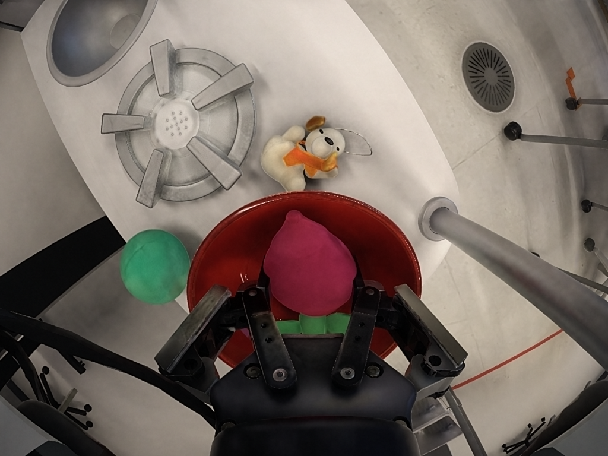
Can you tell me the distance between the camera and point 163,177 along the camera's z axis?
0.632ft

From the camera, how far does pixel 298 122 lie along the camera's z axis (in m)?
0.199

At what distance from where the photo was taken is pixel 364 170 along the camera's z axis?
0.700 ft

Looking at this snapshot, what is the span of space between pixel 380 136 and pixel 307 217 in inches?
3.67

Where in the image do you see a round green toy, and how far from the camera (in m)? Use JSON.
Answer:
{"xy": [146, 279], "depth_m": 0.170}

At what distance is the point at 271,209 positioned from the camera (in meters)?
0.163

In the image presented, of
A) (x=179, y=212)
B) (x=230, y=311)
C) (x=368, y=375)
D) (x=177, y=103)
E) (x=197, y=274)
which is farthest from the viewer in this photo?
(x=179, y=212)

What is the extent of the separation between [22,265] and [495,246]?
1.879 ft

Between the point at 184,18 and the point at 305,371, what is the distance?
272 millimetres

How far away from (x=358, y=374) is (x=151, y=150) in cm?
22.0

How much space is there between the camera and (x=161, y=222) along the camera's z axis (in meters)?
0.220

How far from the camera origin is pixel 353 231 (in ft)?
0.625

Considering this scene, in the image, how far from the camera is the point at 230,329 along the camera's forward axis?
138 mm

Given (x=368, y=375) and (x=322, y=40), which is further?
(x=322, y=40)

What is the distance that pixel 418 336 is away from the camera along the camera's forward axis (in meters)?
0.115

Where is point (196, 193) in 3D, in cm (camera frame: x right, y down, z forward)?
(-8.9, -2.8, 20.3)

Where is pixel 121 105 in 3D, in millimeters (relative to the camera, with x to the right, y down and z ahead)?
(-159, -106, 174)

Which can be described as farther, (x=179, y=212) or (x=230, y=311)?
(x=179, y=212)
